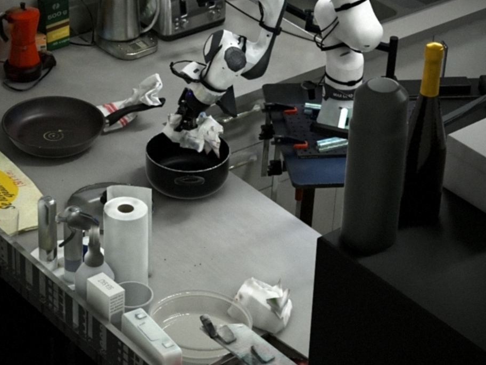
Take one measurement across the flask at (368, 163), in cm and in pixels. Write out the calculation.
Physical span ≈ 10.7 cm
Opposite edges: (346, 161), (403, 167)
Span in the image = √((403 − 346)² + (167 − 161)²) = 57 px
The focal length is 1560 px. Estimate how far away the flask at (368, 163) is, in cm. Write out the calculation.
Depth = focal length × physical span / span in the image = 1560 × 10.7 / 57 = 292.8 cm
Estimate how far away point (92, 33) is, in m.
5.269
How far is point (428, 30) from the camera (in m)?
5.504
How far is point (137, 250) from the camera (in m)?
3.933
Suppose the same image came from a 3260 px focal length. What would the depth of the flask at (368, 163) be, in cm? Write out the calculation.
Depth = focal length × physical span / span in the image = 3260 × 10.7 / 57 = 612.0 cm
